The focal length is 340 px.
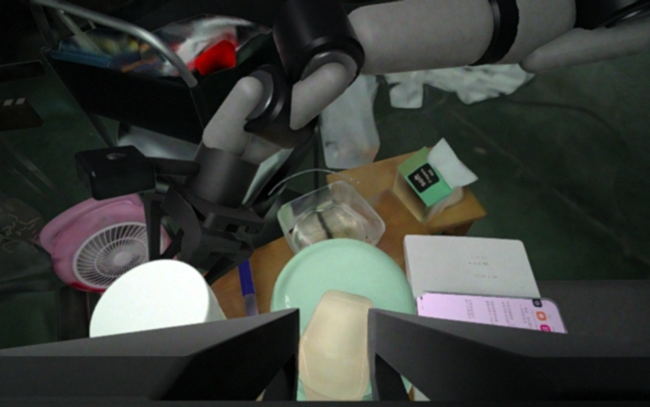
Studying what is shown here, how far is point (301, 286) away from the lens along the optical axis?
14.1 centimetres

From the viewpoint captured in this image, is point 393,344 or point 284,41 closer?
point 393,344

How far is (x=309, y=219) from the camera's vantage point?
0.43 metres

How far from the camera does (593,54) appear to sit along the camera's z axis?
1.016 feet

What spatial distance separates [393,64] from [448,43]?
0.05 meters

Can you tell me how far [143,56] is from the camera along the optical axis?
36.1cm

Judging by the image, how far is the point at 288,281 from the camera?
0.14 m

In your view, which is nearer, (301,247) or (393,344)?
(393,344)

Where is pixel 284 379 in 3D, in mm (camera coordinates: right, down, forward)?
(-10, 42, 83)

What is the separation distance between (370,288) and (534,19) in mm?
297

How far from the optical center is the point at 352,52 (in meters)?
0.26

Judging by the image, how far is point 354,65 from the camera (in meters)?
0.27

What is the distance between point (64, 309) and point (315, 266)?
2.990 feet

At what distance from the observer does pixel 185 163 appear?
0.29 m

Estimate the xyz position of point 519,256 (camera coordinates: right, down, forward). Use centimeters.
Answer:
(24.1, 6.6, 42.5)

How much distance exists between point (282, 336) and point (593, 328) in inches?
31.72

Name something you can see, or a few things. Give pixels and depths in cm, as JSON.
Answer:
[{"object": "tissue pack", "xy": [444, 174], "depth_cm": 65.5}]

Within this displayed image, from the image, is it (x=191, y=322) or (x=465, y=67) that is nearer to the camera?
(x=191, y=322)
